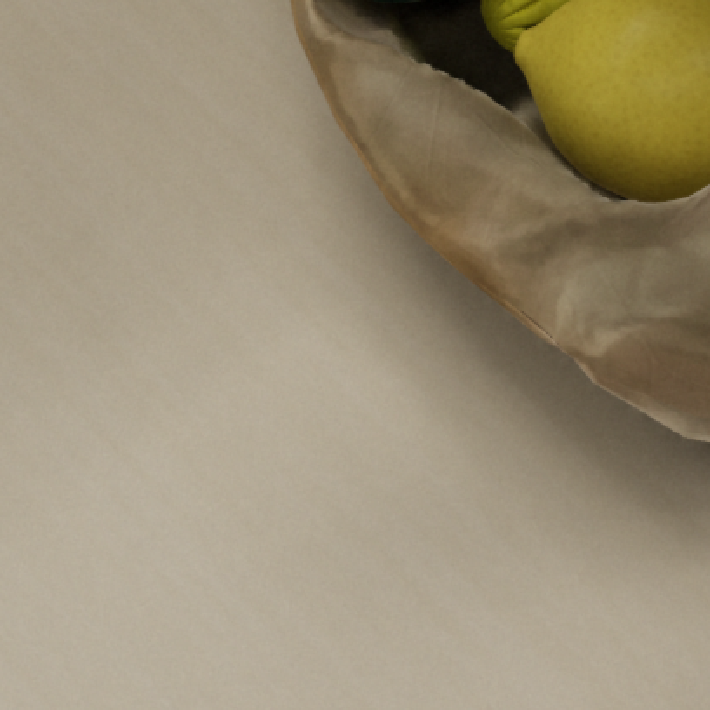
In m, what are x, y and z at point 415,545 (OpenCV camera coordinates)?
(0.008, 0.025, 0.439)

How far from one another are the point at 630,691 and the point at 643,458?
3.6 cm

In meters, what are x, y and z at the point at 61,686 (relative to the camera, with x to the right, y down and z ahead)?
(-0.037, 0.041, 0.427)

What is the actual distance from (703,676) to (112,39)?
0.444ft

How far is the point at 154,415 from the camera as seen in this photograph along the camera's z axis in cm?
45.3

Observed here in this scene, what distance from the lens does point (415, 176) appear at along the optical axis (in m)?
0.439

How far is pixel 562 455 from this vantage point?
0.448 metres

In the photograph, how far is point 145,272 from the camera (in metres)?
0.468

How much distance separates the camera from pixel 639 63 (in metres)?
0.446

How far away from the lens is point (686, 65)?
0.444 meters

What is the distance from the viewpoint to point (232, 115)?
0.485 m

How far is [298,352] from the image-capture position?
0.459m

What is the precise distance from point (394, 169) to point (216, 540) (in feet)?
0.174

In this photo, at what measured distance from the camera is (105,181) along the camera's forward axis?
0.478 metres

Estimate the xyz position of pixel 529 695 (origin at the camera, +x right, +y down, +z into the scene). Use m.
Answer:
(0.022, 0.043, 0.425)
